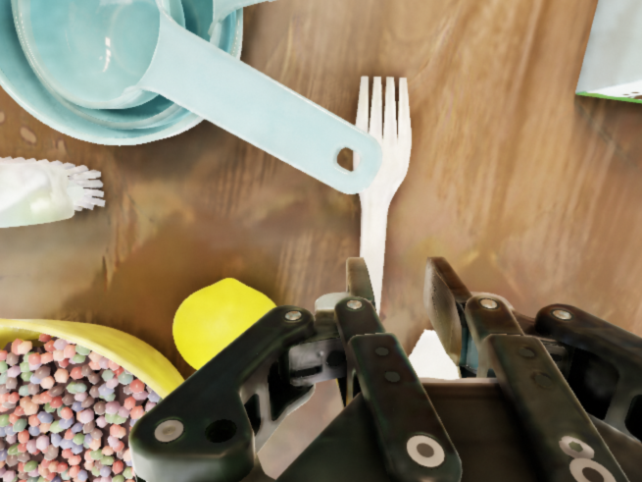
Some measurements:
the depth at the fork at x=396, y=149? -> 7.7 in
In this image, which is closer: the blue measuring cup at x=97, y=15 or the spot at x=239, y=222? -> the blue measuring cup at x=97, y=15
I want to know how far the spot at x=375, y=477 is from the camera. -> 2.8 in
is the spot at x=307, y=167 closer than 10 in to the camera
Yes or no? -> yes
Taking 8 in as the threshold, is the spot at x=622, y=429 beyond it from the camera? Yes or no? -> no
